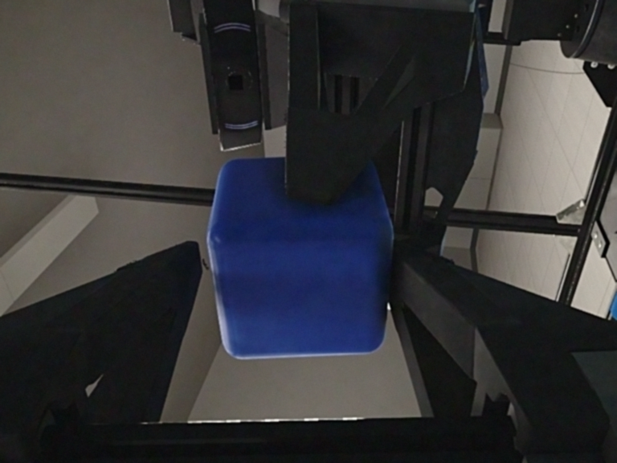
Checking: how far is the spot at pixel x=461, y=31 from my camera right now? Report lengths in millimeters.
The depth is 164 mm.
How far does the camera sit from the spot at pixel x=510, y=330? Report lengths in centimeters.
About 8.9 cm.
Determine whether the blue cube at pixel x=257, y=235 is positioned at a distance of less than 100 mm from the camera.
No
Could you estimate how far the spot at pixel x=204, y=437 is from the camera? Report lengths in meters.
0.084 m or so.
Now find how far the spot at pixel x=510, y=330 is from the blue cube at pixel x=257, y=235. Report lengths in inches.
About 2.4 in, straight-line.
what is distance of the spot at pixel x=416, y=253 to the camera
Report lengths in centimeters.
Approximately 14.1 cm.
